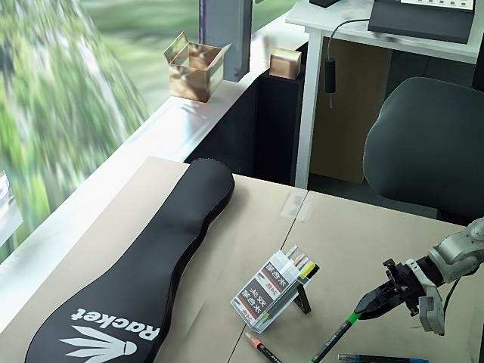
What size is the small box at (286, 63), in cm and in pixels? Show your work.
Actual size ≈ 10.8 cm
Opposite edges: (270, 60), (300, 66)
Size in the image = sqrt((300 - 270)^2 + (66 - 60)^2) = 31 px
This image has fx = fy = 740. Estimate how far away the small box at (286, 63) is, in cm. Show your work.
Depth = focal length * actual size / size in the image = 740 * 10.8 / 31 = 257.8 cm
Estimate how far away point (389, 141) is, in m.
1.950
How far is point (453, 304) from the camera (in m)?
1.378
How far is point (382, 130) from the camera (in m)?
1.976
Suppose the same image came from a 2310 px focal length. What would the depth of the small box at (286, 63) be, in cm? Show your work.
Depth = focal length * actual size / size in the image = 2310 * 10.8 / 31 = 804.8 cm
